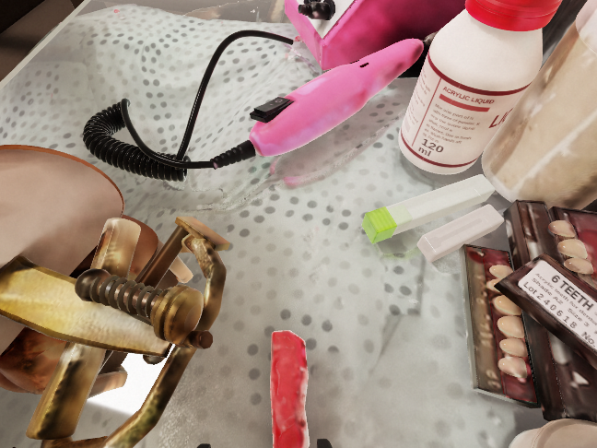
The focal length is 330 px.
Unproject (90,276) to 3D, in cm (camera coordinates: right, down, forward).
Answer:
(-4.4, 1.1, 7.0)

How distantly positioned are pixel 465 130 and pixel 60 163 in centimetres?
16.3

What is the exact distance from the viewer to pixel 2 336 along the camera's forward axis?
0.086 meters

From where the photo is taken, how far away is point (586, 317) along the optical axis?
0.124 m

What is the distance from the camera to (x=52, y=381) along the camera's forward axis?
6.7cm

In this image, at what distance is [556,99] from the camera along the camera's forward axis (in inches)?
5.15

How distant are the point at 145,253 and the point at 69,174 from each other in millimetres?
39

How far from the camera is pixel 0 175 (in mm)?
93

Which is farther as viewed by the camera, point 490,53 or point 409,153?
point 409,153

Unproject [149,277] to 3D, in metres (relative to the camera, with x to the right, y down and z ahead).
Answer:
(-0.037, 0.013, 0.082)

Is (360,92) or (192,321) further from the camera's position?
(360,92)

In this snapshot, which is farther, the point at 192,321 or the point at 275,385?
the point at 275,385

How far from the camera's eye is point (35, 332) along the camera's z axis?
110 mm

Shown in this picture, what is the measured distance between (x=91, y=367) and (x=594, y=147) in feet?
0.597

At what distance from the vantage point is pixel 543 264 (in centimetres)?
13.5

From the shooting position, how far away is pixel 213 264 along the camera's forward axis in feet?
0.262

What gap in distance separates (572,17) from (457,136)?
0.148 meters
